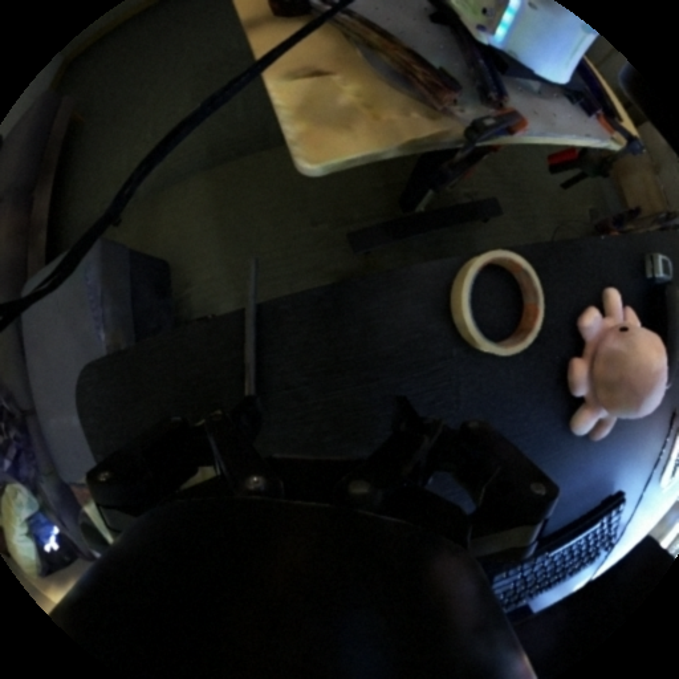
**Question:** What depth would a depth sensor at the camera report for the beige tape roll at <509, 348>?
**Answer:** The depth is 8.4 in.

**Question:** Length of the straight line joining the thin rod at <251, 264> and the surface at <240, 426>?
**Answer:** Looks like 6.0 in.

**Question:** Of the two, the surface at <484, 451> and the thin rod at <251, 264>, which is closest to the camera?
**Answer:** The surface at <484, 451>, by the look of it.

**Question:** How far away from the viewer does the surface at <560, 447> sit?
**Answer:** I'd say 9.7 in.

**Question:** Is the surface at <240, 426> nearer the camera than the surface at <203, 202>, or is it the reverse?
**Answer:** The surface at <240, 426> is closer to the camera.

**Question:** Quick one: depth of the surface at <500, 468>?
**Answer:** Around 2.7 in.

**Question:** Which is farther away in this picture, the surface at <228, 138> or the surface at <304, 352>?
**Answer:** That would be the surface at <228, 138>.

